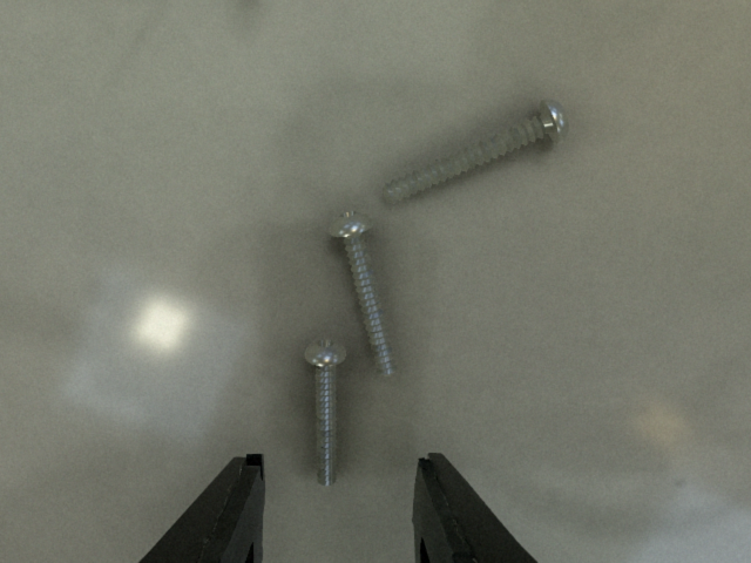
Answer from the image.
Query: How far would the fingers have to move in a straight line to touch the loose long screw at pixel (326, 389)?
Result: From the fingertips, the distance to the loose long screw at pixel (326, 389) comes to 1.8cm.
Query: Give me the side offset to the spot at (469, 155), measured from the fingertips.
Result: The lateral shift required before the jaws line up with the spot at (469, 155) is 2.3cm to the right.
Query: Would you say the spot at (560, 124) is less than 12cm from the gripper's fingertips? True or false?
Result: true
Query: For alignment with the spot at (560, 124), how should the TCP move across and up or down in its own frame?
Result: To center the spot at (560, 124) on the tool axis, the gripper moves 3.8cm to the right and 5.9cm up.
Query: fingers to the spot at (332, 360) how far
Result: The distance separating the spot at (332, 360) from the fingertips is 2.2cm.
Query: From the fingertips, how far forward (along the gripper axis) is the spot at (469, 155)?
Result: Measured along the approach axis, the fingertips are short of the spot at (469, 155) by 2.3cm.
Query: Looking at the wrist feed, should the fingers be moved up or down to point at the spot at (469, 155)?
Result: To line up on the spot at (469, 155), the camera view shows the gripper should go up.
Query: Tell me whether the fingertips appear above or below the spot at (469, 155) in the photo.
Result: In the photo, the fingertips are below the spot at (469, 155).
